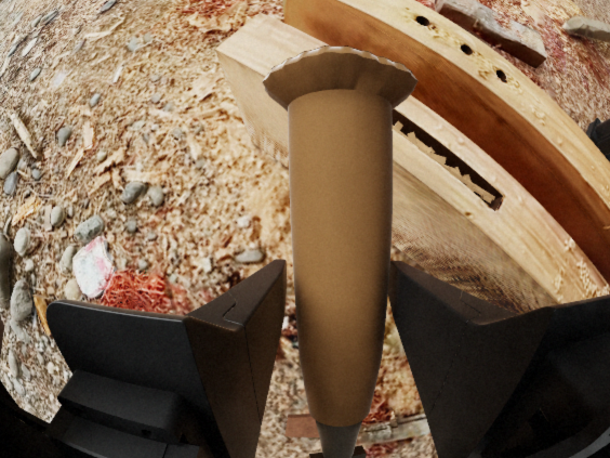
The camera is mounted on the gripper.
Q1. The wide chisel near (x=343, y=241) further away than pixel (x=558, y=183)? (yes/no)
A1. no

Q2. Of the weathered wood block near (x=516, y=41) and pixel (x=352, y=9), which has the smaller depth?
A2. pixel (x=352, y=9)

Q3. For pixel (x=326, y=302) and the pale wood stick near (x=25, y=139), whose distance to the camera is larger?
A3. the pale wood stick near (x=25, y=139)

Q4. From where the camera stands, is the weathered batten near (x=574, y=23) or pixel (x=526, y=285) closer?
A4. pixel (x=526, y=285)

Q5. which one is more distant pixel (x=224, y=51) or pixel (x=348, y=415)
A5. pixel (x=224, y=51)

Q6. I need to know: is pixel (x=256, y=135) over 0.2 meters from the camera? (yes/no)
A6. yes

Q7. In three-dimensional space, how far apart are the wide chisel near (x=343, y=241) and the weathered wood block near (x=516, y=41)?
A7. approximately 0.540 meters

